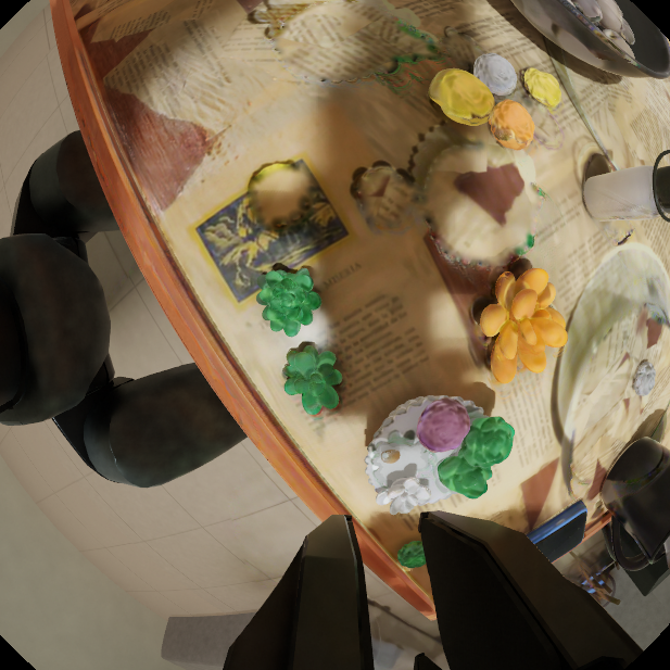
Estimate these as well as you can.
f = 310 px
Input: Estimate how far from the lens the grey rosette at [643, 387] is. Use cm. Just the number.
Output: 14.8
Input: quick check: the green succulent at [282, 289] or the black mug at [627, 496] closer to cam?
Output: green succulent
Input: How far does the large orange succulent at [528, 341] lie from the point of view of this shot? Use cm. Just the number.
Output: 12.0
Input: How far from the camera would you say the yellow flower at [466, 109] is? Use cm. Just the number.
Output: 10.7
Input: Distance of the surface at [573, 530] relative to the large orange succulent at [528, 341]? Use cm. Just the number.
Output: 22.3
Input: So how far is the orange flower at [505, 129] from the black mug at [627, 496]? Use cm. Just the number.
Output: 28.2
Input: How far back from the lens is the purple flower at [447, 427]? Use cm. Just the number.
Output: 12.1
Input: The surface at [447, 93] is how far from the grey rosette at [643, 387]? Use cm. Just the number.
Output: 24.0
